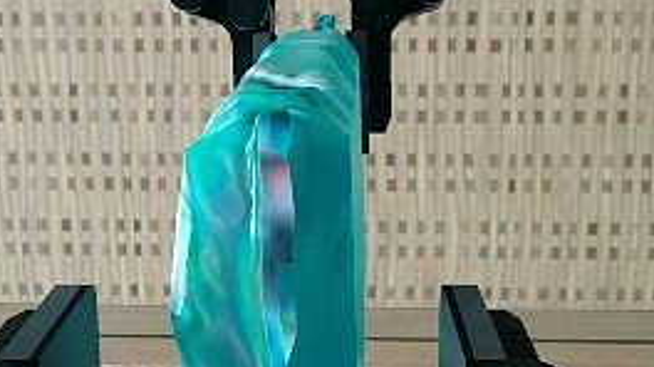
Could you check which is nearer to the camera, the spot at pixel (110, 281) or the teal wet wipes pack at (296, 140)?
The teal wet wipes pack at (296, 140), it seems.
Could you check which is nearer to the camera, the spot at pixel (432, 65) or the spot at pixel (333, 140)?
The spot at pixel (333, 140), it seems.
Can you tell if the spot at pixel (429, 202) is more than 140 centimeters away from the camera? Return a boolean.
false
